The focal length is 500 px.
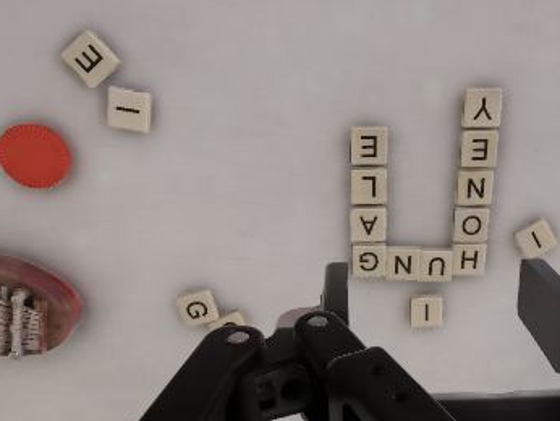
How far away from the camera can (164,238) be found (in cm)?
29.0

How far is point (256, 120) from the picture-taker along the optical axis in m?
0.26

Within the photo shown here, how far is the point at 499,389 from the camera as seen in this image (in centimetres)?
29.8

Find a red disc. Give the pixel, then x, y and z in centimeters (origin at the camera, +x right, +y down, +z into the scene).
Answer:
(39,148), at (-11.3, -3.0, 27.6)

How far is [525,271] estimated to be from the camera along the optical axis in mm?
152

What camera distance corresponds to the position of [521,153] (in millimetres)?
252

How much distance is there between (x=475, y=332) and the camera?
28.7 centimetres

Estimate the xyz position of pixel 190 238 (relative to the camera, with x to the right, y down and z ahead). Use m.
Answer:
(-0.045, 0.016, 0.289)

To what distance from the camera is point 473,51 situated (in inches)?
9.46

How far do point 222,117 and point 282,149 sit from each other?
33mm

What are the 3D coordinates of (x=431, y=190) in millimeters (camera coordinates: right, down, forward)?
(84, -11, 264)

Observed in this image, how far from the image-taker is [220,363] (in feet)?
0.35

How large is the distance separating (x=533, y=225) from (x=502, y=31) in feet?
0.34
